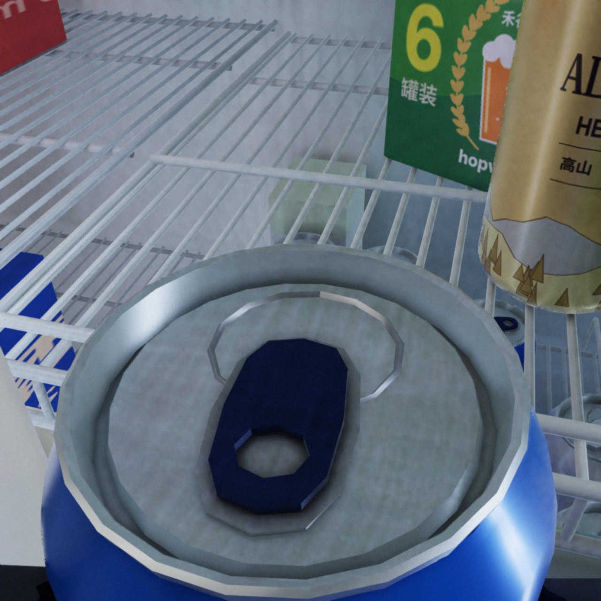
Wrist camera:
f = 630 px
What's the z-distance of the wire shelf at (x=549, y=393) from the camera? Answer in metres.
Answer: approx. 0.628 m
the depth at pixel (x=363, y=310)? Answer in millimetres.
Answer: approx. 89 mm
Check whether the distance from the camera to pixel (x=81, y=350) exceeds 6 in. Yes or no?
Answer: no
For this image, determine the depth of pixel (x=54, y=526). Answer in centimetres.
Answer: approx. 7.0 cm
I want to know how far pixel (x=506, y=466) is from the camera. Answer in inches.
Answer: approx. 2.5 in
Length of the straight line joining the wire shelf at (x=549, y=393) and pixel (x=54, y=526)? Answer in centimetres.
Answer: approx. 62.5 cm
